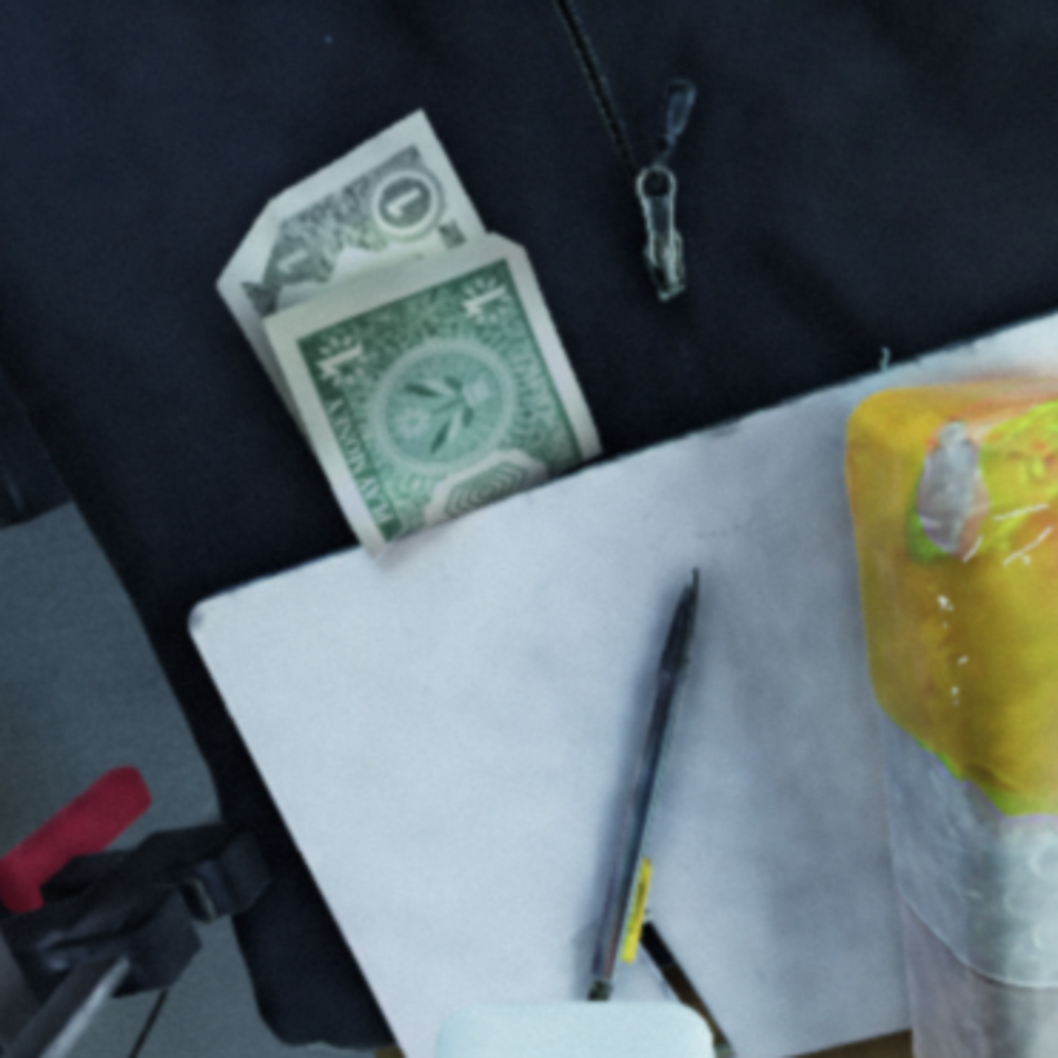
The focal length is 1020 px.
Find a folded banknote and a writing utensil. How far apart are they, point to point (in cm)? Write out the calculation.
Folded banknote: at (417, 386), depth ≈ 25.2 cm
Writing utensil: at (614, 948), depth ≈ 29.9 cm
Gap across the image ≈ 16.2 cm
Depth gap = 29.9 - 25.2 = 4.7 cm
Distance = √(gap across the image² + depth gap²) = √(16.2² + 4.7²) = 16.9 cm
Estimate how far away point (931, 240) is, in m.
0.246
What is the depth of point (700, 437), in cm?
25.3
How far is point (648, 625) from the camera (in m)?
0.272
